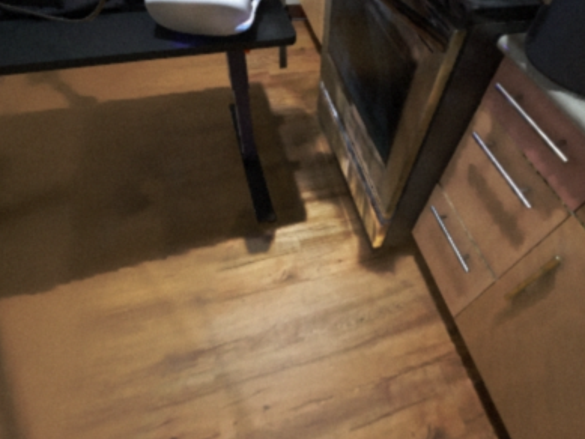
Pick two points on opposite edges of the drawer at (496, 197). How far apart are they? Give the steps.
Real span ≈ 29.4 cm
Edge pixels: (455, 149), (536, 245)
Span in pixels = sqrt((536 - 455)^2 + (245 - 149)^2) = 126 px
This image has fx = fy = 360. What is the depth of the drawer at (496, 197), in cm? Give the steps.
Distance = focal length * real span / span in pixels = 360 * 29.4 / 126 = 84.0 cm
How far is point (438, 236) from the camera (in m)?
1.056
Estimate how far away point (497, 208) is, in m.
0.796
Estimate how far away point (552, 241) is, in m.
0.659
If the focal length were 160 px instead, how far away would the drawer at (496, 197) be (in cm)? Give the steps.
Distance = focal length * real span / span in pixels = 160 * 29.4 / 126 = 37.3 cm
